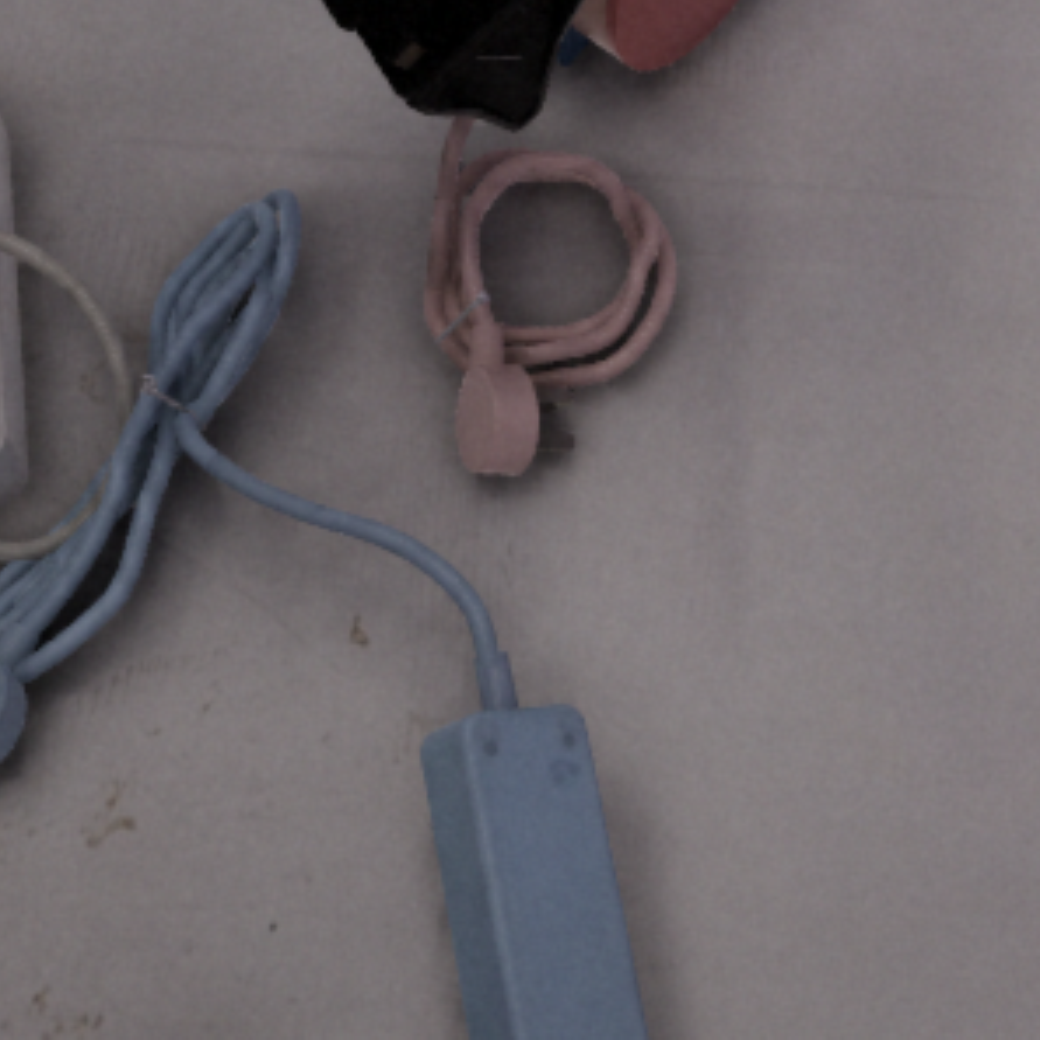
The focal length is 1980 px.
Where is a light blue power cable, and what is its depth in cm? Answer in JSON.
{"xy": [442, 579], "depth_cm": 59.0}
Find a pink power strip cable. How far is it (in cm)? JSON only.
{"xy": [453, 145], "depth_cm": 67.1}
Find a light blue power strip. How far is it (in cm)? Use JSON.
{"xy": [534, 786], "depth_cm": 56.5}
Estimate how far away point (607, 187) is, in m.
0.706
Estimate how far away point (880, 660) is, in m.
0.648
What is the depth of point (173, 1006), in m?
0.589
